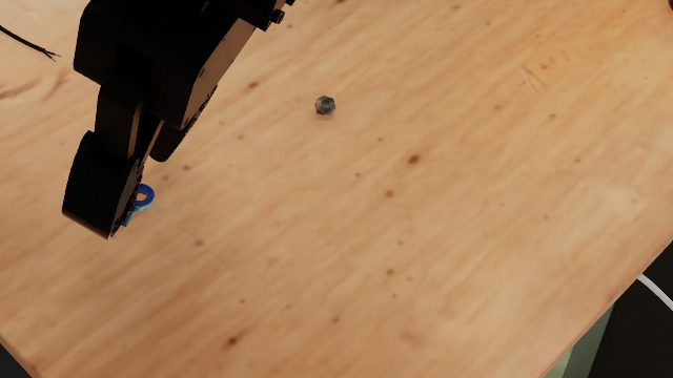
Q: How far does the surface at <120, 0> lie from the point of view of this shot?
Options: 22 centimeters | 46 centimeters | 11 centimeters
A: 46 centimeters
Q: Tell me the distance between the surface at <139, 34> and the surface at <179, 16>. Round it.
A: 2 centimeters
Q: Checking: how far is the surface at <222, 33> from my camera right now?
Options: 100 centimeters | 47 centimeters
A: 47 centimeters
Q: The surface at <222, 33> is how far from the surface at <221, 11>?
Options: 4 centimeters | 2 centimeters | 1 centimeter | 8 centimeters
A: 1 centimeter
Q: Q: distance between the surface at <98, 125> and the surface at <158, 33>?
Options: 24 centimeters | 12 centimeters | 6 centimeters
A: 6 centimeters
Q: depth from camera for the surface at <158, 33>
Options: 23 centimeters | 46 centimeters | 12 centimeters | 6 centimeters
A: 46 centimeters
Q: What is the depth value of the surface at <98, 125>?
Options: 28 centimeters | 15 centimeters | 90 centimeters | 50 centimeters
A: 50 centimeters
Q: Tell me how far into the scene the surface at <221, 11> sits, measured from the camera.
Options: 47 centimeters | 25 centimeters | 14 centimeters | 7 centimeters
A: 47 centimeters
